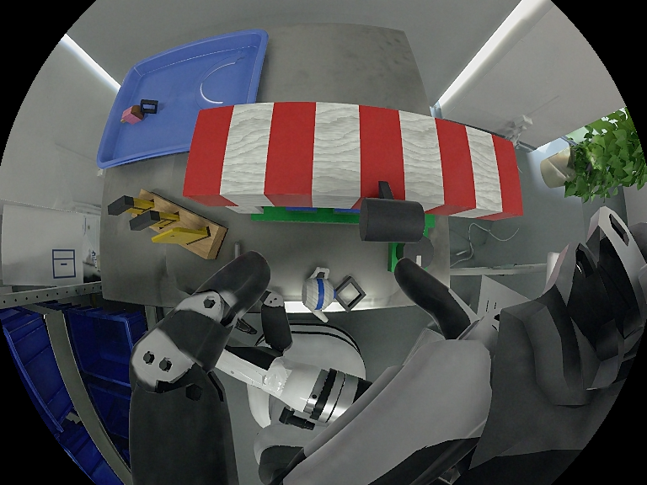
As far as I can tell, the teapot at x=316, y=294 is 0.252 m from the camera.
As far as I can tell, point x=326, y=96 is 0.303 m from the camera.
As far as I can tell, point x=300, y=383 is 0.183 m from the camera.
As far as I can tell, point x=215, y=38 is 0.268 m from the camera.
As far as I can tell, point x=391, y=140 is 0.131 m from the camera.
